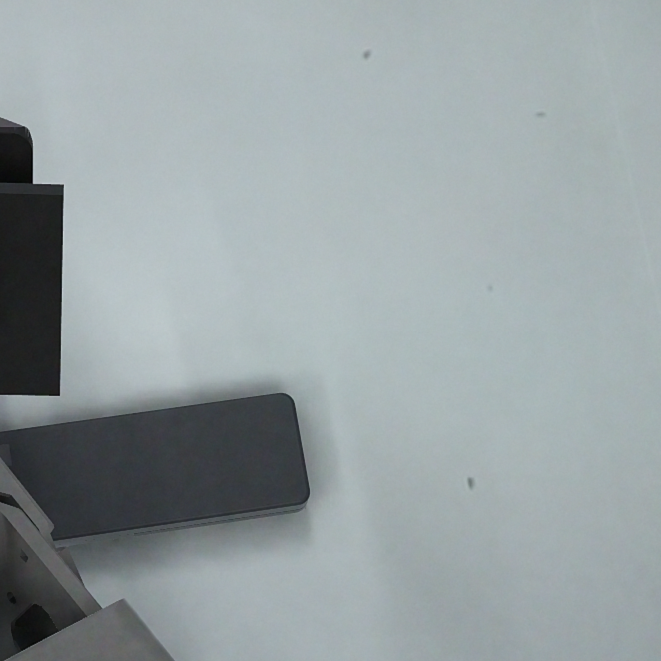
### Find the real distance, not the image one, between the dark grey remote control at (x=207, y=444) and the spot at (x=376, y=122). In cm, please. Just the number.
13.4

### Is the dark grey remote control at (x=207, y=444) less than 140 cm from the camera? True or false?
true

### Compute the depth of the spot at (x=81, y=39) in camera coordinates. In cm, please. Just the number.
81.1

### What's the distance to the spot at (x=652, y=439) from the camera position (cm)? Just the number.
78.9

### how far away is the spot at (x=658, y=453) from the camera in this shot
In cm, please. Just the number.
78.7

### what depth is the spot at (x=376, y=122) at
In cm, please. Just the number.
81.3

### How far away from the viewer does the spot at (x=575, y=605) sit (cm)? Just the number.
76.9

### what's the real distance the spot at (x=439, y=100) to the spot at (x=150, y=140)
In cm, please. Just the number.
10.2

